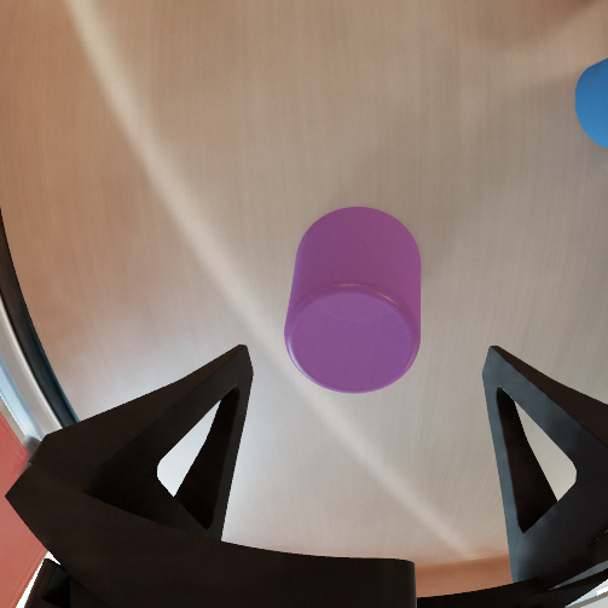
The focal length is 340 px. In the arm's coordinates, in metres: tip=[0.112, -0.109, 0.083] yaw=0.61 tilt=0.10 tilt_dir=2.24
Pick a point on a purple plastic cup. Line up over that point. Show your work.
Purple plastic cup: pixel (333, 333)
Spot straight below the gripper: (368, 331)
Offset right in the picture: about -0.014 m
Offset up in the picture: about -0.001 m
Picture right, in the arm's axes = (cos(yaw), sin(yaw)) = (cos(0.61), sin(0.61)) = (0.820, 0.573)
Picture up, in the arm's axes = (-sin(yaw), cos(yaw)) = (-0.573, 0.820)
Move = offset right * picture right + offset up * picture up = -0.014 * (0.820, 0.573) + (-0.001) * (-0.573, 0.820) = (-0.011, -0.009) m
Target = tip + move = (0.112, -0.109) + (-0.011, -0.009) = (0.101, -0.118) m
Distance to move = sqrt((-0.011)^2 + (-0.009)^2) = 0.014 m
Already lined up (within 0.02 m)? 0.014 < 0.02, so yes
